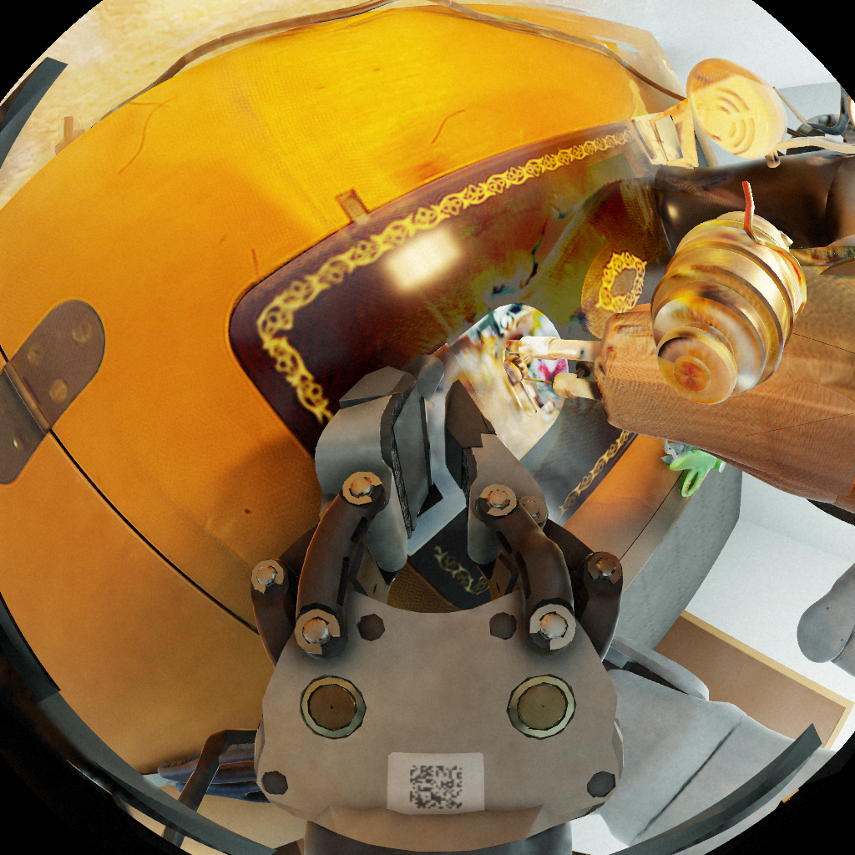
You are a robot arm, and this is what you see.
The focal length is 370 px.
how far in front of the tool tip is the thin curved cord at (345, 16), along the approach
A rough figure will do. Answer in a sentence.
The approach depth from the fingertips to the thin curved cord at (345, 16) is about 6 centimeters.

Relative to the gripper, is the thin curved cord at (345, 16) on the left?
Yes.

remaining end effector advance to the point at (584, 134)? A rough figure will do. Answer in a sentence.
Depth-wise, along the approach, the point at (584, 134) lies in front of the fingers by 13 centimeters.

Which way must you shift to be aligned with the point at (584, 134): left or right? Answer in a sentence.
From the hand's current position, the point at (584, 134) is to the right.

